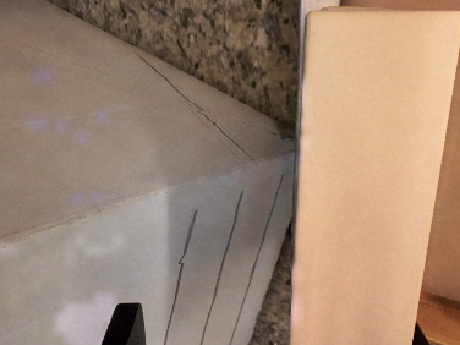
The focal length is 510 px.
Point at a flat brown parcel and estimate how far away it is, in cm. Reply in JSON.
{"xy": [385, 109], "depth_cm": 8.8}
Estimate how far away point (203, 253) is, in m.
0.297
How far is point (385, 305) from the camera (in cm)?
10.1
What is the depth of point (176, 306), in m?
0.303
